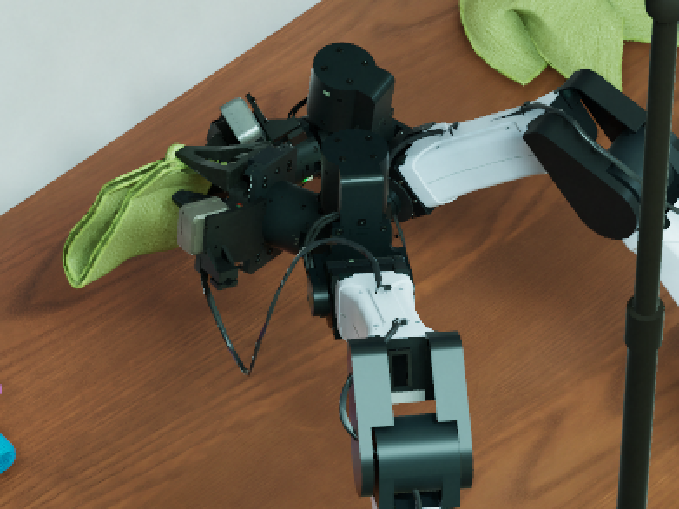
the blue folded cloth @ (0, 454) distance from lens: 15.0 feet
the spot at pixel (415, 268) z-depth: 15.6 feet
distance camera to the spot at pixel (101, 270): 14.7 feet
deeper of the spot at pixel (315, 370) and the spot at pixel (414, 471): The spot at pixel (315, 370)
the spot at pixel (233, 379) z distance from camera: 15.3 feet
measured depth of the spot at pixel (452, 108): 16.1 feet
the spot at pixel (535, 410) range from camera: 15.2 feet
